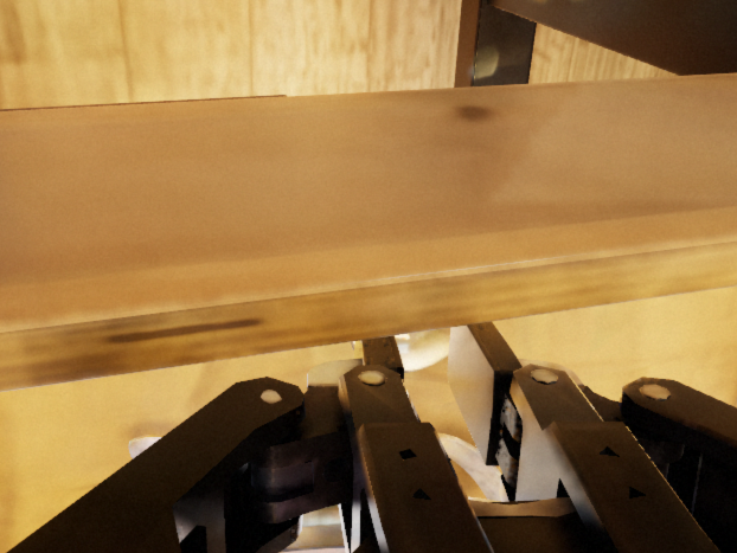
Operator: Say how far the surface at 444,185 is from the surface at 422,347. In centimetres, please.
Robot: About 8.9 cm.
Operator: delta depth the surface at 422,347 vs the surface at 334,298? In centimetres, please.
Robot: 11.4 cm farther.
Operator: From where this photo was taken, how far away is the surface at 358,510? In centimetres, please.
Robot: Roughly 10.4 cm from the viewpoint.
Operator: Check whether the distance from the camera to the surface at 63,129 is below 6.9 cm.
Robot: no
